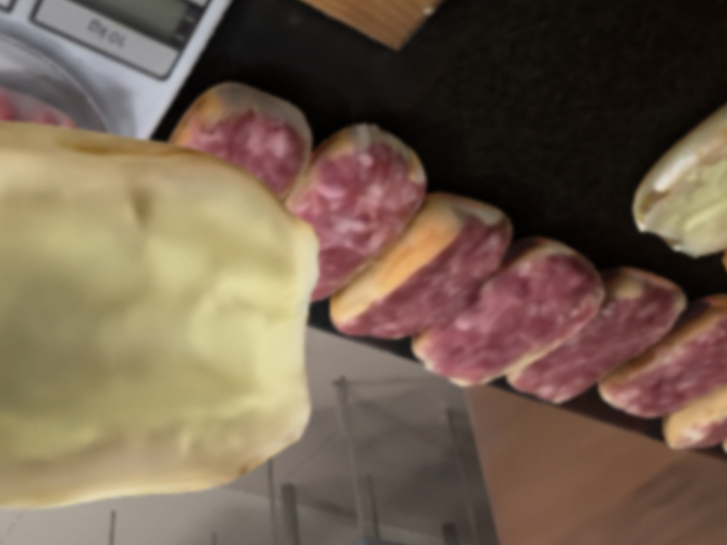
[INFO] depth at the spot at (567,453): 134 centimetres
[INFO] which nearer the spot at (685,228) vs the spot at (625,374): the spot at (685,228)
[INFO] measured depth of the spot at (683,228): 56 centimetres
[INFO] the spot at (161,318) distance from viewpoint: 18 centimetres
[INFO] the spot at (453,185) depth: 54 centimetres
